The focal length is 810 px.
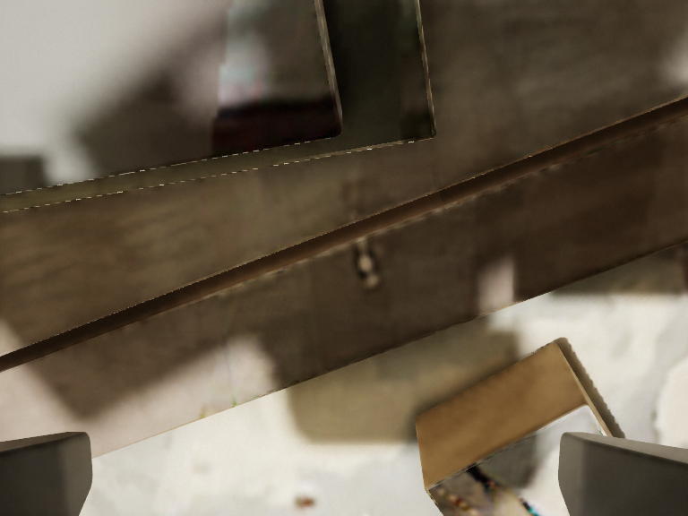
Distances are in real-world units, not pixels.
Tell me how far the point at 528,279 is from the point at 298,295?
0.202ft

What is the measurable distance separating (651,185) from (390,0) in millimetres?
90

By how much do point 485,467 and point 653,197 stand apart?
8.5 cm

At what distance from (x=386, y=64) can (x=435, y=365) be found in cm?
11.6

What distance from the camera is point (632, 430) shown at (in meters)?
0.26

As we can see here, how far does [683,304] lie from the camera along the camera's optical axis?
248mm

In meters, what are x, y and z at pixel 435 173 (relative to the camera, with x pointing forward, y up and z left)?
(0.211, 0.022, -0.024)

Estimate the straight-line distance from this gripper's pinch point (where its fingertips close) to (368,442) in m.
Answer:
0.12

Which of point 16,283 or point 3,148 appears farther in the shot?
point 16,283

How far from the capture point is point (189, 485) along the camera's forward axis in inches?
10.66

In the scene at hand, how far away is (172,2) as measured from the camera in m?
0.14

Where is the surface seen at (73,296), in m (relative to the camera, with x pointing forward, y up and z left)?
(0.223, -0.011, 0.074)

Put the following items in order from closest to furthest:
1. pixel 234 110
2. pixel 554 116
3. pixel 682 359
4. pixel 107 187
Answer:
1. pixel 234 110
2. pixel 107 187
3. pixel 554 116
4. pixel 682 359

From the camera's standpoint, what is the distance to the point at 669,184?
208 mm

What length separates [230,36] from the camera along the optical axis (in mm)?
147

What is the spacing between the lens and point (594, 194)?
209mm

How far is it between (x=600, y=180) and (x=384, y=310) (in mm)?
66

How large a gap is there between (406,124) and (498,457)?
0.10 meters

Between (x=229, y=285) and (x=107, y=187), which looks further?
(x=229, y=285)

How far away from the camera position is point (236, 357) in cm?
22.6

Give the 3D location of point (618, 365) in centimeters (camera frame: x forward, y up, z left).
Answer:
(25.5, -3.4, -8.6)

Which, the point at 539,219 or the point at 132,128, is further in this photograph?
the point at 539,219

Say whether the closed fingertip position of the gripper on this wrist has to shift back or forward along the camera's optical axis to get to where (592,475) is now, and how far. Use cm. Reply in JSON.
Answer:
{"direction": "back", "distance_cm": 1.9}

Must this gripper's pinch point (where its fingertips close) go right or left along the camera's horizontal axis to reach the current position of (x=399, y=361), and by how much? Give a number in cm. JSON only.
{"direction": "right", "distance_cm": 2.1}

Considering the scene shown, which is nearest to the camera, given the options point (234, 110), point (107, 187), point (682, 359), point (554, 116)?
point (234, 110)

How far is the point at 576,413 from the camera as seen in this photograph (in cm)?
21.7

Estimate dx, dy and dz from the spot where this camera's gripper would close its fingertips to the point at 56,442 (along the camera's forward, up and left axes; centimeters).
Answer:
(-1.8, 0.6, 4.3)
